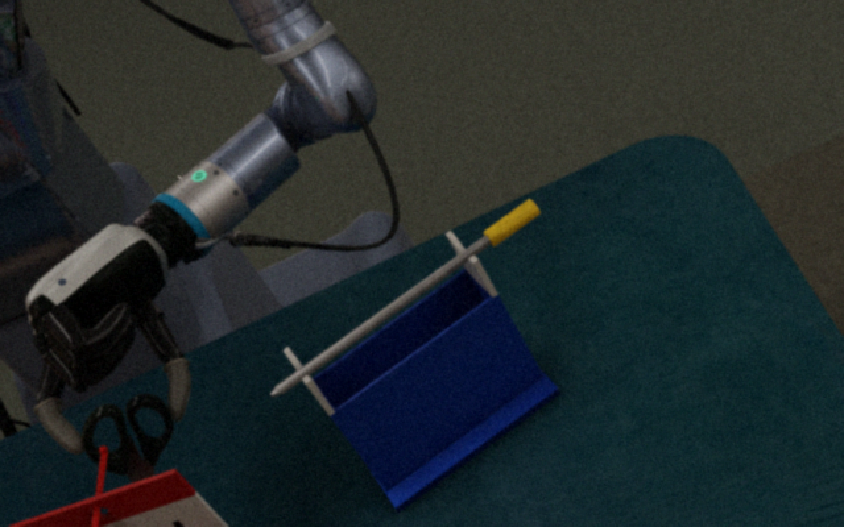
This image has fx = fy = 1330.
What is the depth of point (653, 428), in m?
1.004
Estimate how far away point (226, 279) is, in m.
1.604
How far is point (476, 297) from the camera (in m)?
1.054
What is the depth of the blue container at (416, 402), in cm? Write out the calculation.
Physical span ≈ 15.6 cm
Edges: (351, 445), (515, 326)
Span in the image = √((515 - 351)² + (445 - 326)²) = 203 px
Depth = focal length · physical span / span in the image = 1330 · 15.6 / 203 = 102.2 cm
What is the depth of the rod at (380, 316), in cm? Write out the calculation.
Physical span ≈ 24.3 cm
Edges: (271, 395), (536, 205)
Span in the image = √((536 - 271)² + (395 - 205)²) = 326 px
Depth = focal length · physical span / span in the image = 1330 · 24.3 / 326 = 99.1 cm
